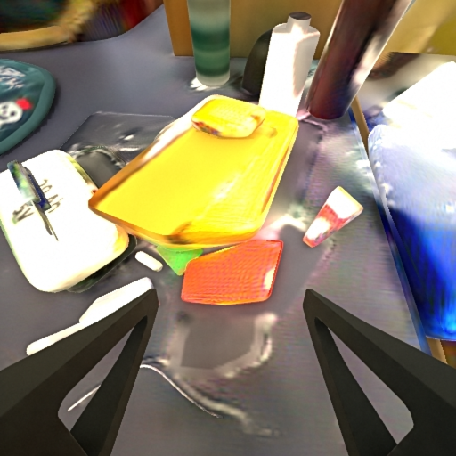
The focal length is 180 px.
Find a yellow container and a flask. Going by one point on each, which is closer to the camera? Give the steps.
Yellow container: pixel (170, 203), depth ≈ 15.2 cm
Flask: pixel (340, 56), depth ≈ 20.1 cm
Compare the depths: 15.2 < 20.1
Answer: yellow container
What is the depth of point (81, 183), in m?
0.178
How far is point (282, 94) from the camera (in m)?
0.222
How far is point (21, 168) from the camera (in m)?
0.167
